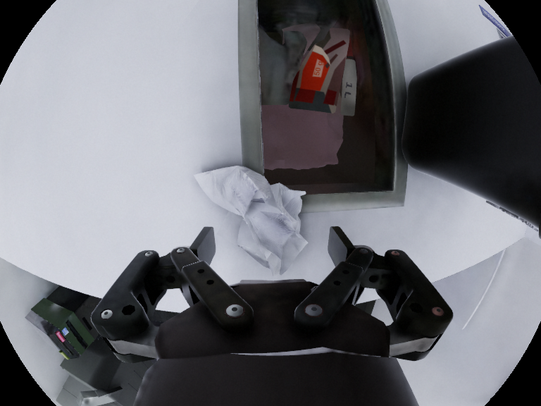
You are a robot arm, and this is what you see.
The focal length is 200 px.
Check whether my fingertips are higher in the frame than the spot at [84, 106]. no
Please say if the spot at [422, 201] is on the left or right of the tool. right
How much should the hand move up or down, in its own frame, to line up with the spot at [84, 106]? 13.4cm up
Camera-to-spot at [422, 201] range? 18.7cm
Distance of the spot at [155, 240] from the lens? 19.2cm
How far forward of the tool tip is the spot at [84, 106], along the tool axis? 2.1cm
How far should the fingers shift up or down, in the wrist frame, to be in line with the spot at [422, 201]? 1.7cm up
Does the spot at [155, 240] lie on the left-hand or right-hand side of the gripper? left
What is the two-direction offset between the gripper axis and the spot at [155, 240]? 12.5cm to the left and 2.4cm down
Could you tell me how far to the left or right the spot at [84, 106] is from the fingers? 21.4cm to the left
